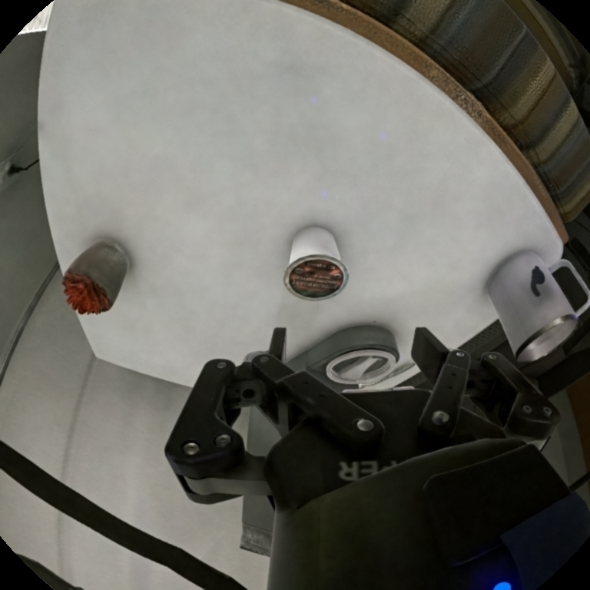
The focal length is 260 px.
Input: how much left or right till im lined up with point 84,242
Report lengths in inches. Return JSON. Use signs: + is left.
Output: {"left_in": 10.5}
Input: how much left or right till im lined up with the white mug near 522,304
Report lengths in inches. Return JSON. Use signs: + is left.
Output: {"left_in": -7.7}
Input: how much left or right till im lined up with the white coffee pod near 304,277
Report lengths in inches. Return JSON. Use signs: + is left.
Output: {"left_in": 1.2}
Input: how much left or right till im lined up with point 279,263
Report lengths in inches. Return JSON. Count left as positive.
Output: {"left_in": 2.1}
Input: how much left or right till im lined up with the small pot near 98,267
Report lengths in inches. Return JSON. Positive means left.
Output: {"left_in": 8.5}
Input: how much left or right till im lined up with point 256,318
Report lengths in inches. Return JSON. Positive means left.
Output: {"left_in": 3.4}
